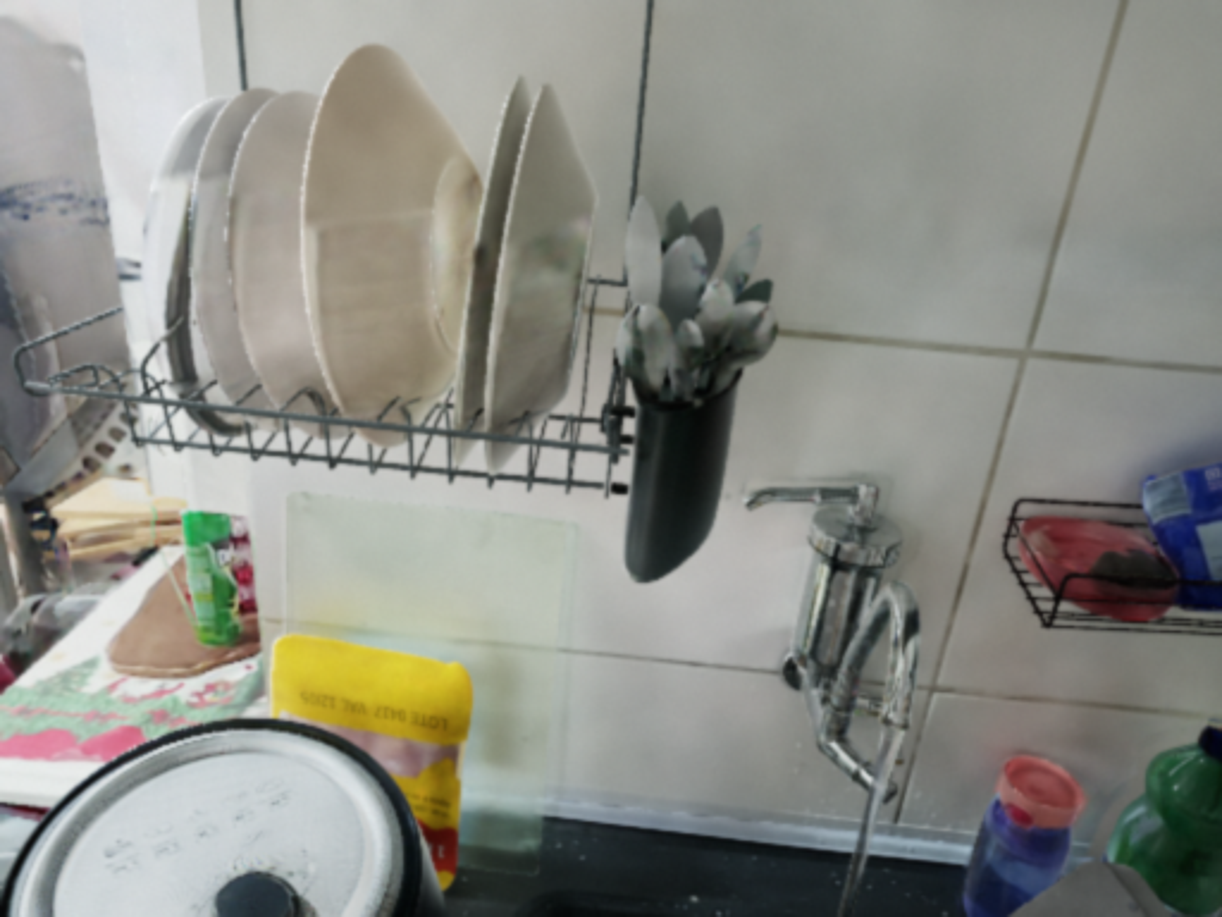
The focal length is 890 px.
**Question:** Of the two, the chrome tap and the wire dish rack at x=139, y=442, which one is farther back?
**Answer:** chrome tap

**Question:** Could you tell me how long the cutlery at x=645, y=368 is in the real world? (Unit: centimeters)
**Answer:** 4.9

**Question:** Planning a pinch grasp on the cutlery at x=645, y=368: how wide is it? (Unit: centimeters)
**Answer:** 3.0

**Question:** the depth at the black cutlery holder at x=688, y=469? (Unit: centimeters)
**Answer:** 51.4

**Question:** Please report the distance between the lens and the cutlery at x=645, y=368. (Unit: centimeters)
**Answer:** 47.8

